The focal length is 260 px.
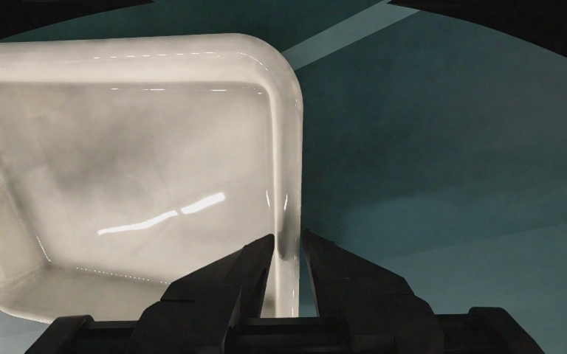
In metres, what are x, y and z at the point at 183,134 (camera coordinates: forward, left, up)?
(0.178, 0.069, 0.029)

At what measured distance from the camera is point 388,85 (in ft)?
0.468

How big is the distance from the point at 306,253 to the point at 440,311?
4.97 inches

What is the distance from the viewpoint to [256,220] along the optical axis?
194 mm

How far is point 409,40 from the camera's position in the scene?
133 millimetres

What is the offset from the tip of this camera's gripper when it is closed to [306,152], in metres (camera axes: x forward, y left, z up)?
(0.006, -0.011, 0.055)

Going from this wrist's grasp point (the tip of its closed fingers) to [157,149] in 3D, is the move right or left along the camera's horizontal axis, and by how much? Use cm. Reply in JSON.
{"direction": "left", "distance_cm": 9.4}

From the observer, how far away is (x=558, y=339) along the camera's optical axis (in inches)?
7.15

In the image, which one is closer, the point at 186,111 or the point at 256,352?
the point at 256,352

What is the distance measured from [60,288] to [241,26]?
287 mm

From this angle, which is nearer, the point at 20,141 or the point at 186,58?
the point at 186,58

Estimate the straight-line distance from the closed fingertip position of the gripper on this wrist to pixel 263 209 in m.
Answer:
0.036

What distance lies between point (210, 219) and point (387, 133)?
14.1 cm

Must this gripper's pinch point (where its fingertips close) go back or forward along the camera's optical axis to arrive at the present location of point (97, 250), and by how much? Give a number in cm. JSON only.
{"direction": "forward", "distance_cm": 7.9}

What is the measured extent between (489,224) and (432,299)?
2.75 inches

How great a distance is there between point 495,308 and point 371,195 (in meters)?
0.090

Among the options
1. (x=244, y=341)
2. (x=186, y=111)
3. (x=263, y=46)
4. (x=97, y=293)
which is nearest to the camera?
(x=244, y=341)

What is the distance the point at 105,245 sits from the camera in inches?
9.26

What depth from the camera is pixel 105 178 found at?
0.673 ft

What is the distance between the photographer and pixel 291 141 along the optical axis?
121mm

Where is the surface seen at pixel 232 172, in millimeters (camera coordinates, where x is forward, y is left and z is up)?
(182, 36, 3)

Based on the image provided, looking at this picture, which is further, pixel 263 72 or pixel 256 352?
pixel 263 72

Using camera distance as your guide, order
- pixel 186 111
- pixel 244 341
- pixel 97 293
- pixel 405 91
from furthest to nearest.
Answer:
pixel 97 293 > pixel 186 111 > pixel 405 91 > pixel 244 341

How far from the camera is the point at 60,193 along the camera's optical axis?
0.729 feet

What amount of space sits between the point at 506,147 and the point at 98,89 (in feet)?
0.844

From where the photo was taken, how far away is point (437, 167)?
0.505 feet

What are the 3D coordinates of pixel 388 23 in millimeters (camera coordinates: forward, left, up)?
(132, -54, 79)
